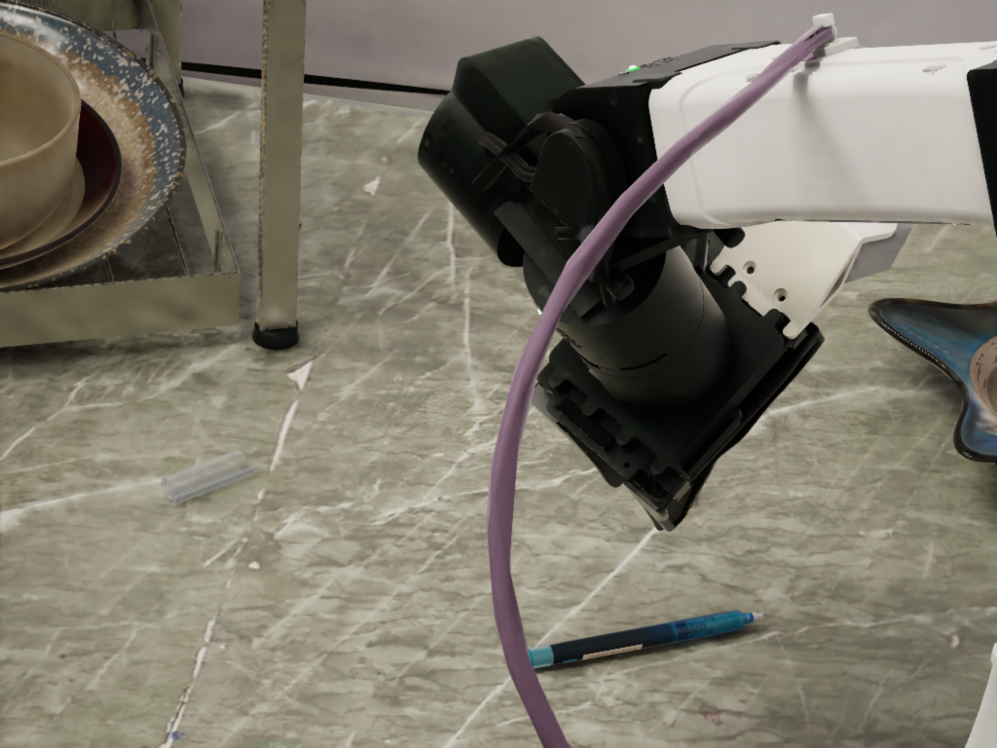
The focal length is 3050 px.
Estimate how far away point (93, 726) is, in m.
1.338
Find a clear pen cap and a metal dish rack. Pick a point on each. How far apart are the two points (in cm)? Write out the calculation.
Clear pen cap: at (179, 482), depth ≈ 147.2 cm
Metal dish rack: at (274, 173), depth ≈ 153.9 cm
Difference in the image plane ≈ 15.8 cm
Depth difference = 153.9 − 147.2 = 6.7 cm
Distance = √(difference in the image plane² + depth difference²) = √(15.8² + 6.7²) = 17.2 cm
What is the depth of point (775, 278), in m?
1.246
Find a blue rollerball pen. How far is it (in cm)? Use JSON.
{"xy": [683, 632], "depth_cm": 141.0}
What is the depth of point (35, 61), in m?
1.611
